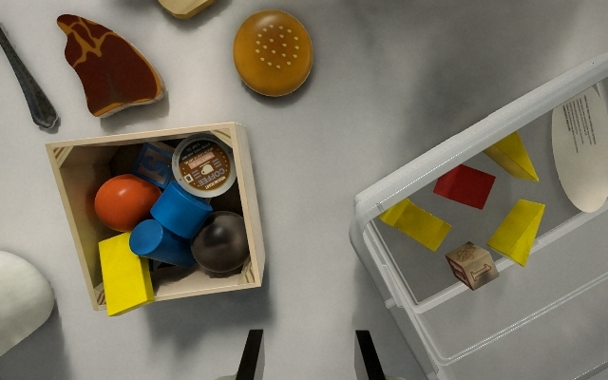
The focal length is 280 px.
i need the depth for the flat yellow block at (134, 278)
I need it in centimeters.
21.1cm
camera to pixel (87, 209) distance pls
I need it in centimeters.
21.8cm
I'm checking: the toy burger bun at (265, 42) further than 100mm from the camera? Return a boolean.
true
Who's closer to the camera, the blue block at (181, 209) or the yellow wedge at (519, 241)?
the blue block
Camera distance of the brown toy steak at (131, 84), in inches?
9.2in
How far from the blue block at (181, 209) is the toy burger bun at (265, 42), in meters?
0.154m
